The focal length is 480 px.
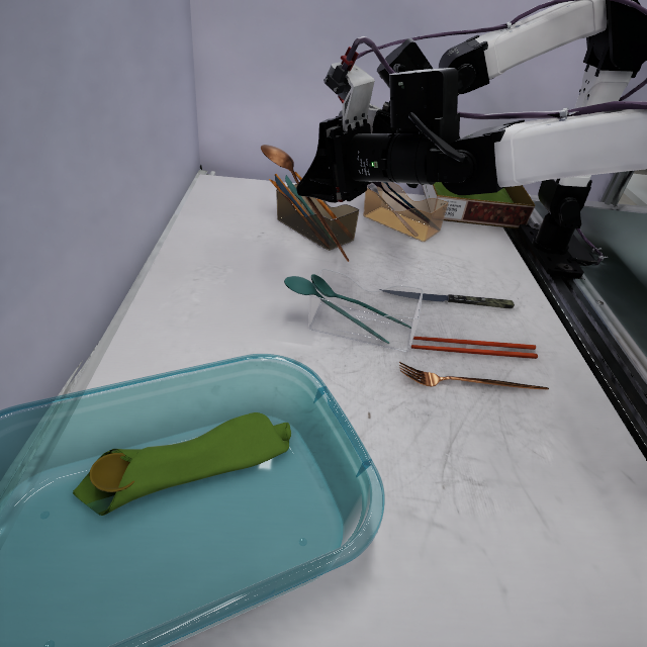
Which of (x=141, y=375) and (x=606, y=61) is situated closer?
(x=141, y=375)

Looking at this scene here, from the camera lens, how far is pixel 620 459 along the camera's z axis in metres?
0.59

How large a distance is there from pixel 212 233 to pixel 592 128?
672 millimetres

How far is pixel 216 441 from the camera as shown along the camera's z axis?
51.4cm

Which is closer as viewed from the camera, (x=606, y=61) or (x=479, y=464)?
(x=479, y=464)

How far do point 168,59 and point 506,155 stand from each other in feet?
2.29

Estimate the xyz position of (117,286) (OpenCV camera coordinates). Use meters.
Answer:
(-0.319, -0.057, 0.741)

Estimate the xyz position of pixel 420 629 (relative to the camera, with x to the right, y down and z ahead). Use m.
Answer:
(0.085, 0.268, 0.419)

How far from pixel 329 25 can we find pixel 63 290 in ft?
2.63

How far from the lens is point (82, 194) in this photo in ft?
1.99

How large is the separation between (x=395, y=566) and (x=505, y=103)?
1.05 metres

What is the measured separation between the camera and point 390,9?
1.00 meters

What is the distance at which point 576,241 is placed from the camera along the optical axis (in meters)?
1.05

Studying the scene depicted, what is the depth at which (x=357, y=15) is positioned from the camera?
1.00m

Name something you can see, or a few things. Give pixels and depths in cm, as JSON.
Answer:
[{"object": "amber utensil tray", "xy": [401, 219], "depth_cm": 97.8}, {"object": "copper spoon", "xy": [280, 160], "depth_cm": 67.3}, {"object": "orange chopstick", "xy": [525, 347], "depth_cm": 73.4}, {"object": "serrated knife", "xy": [430, 297], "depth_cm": 81.3}, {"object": "teal spoon", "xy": [300, 288], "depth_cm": 67.0}]

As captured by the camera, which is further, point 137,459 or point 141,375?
point 141,375

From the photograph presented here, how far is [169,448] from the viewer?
499mm

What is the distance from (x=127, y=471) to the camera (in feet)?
1.55
